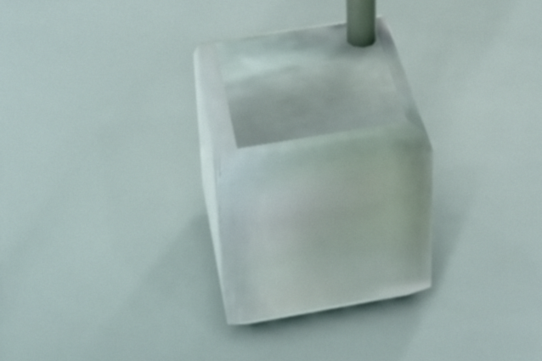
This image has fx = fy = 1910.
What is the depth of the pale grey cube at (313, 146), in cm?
54.9
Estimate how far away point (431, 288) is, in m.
0.554
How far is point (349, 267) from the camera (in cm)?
53.2
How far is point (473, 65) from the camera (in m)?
0.650
